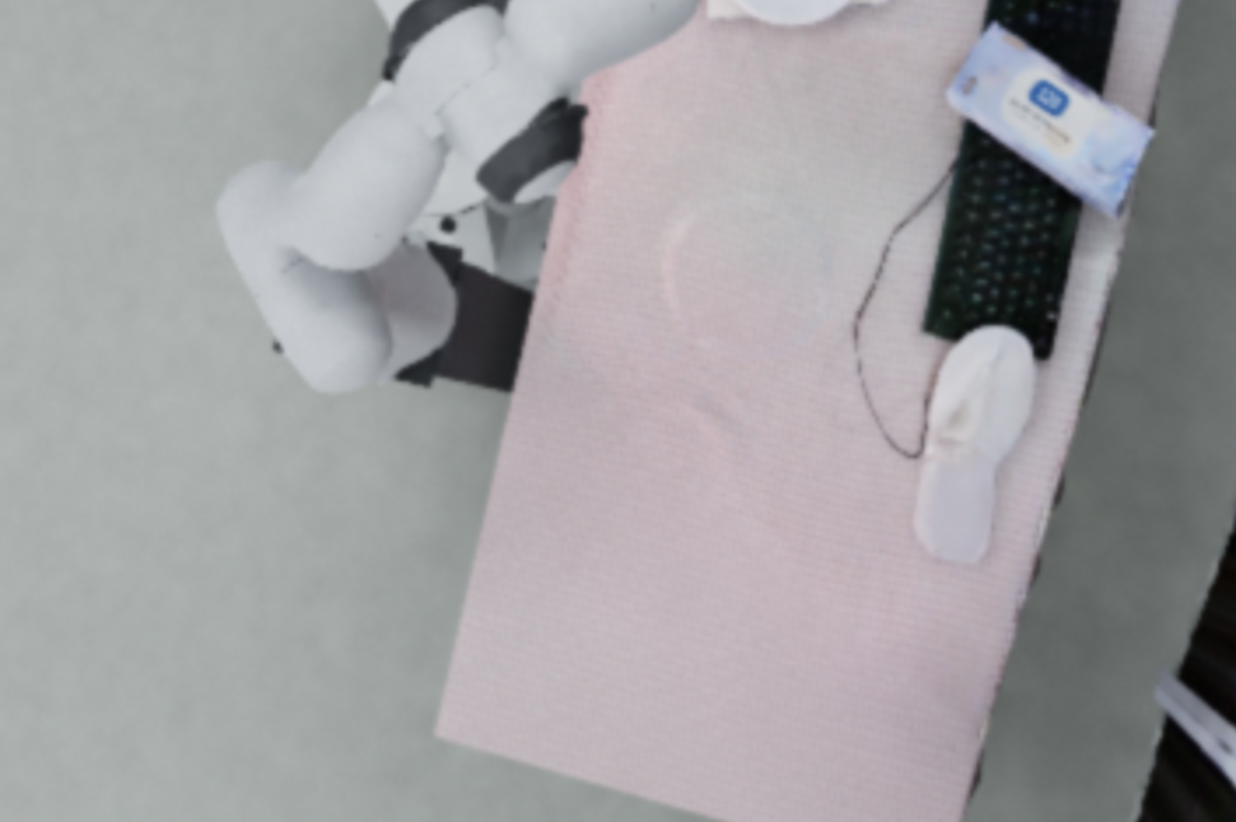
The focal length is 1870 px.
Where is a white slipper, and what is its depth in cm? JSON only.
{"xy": [992, 358], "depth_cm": 204.9}
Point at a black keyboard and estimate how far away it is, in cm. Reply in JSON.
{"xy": [1020, 267], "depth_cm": 206.5}
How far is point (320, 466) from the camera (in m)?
3.00
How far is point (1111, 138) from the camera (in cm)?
196.6
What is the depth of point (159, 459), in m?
3.07
